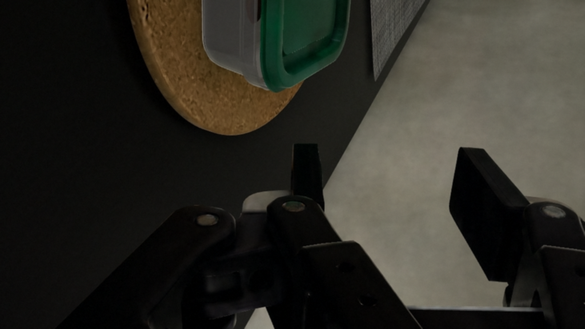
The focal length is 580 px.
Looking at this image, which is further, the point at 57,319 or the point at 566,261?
the point at 57,319

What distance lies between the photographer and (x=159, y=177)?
0.846ft

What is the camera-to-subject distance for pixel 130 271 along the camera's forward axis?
0.331 ft

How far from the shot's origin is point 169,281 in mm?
99

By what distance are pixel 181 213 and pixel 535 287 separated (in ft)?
0.23

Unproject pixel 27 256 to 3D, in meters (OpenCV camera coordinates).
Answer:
(-0.093, 0.032, 0.201)

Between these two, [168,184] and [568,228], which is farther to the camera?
[168,184]

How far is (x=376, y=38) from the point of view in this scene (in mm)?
466

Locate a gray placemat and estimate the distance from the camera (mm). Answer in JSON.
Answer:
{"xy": [384, 28], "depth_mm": 481}

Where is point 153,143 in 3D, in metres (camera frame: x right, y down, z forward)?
(-0.060, -0.009, 0.249)

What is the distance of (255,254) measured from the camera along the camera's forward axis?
4.70 inches

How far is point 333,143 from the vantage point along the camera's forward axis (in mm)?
447

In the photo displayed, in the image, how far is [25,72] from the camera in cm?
18.2

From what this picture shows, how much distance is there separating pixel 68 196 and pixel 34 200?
15 millimetres

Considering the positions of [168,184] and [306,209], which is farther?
[168,184]

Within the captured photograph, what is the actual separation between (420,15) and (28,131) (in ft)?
1.52

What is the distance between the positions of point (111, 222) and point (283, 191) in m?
0.12

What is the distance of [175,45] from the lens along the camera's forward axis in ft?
0.75
